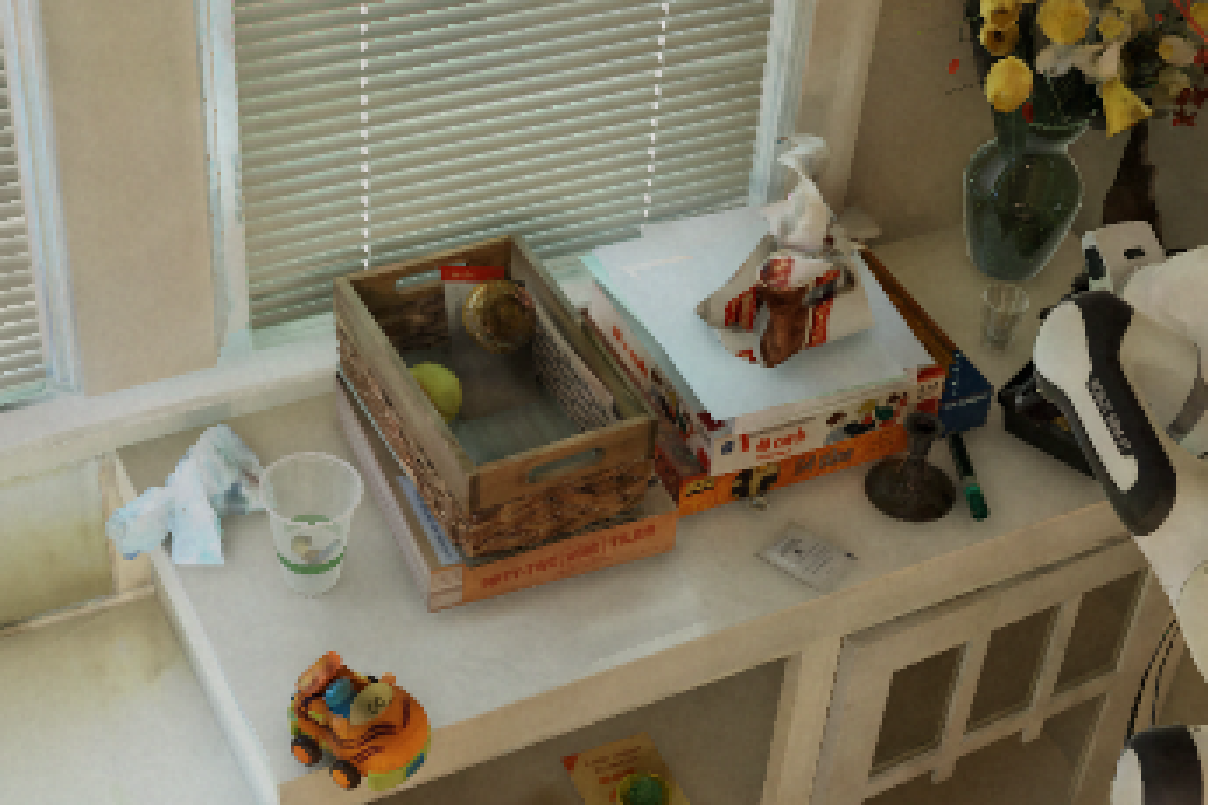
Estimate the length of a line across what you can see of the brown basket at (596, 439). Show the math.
Actual span ≈ 21.8 cm
Endpoints: (396, 455), (591, 328)
Span in pixels = √((591 - 396)² + (455 - 328)²) = 233 px
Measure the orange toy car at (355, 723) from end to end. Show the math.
Actual span ≈ 12.5 cm
Endpoints: (297, 688), (423, 765)
Span in pixels = √((423 - 297)² + (765 - 688)²) = 148 px
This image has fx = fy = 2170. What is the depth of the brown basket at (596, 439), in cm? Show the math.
Distance = focal length · actual span / span in pixels = 2170 · 21.8 / 233 = 203.0 cm
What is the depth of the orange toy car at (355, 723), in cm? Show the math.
Distance = focal length · actual span / span in pixels = 2170 · 12.5 / 148 = 183.3 cm
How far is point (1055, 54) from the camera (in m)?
2.215
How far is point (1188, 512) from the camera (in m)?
1.589
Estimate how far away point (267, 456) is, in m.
2.127
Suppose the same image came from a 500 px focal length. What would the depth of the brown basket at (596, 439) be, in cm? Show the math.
Distance = focal length · actual span / span in pixels = 500 · 21.8 / 233 = 46.8 cm
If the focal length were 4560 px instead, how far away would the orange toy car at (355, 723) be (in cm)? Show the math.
Distance = focal length · actual span / span in pixels = 4560 · 12.5 / 148 = 385.1 cm
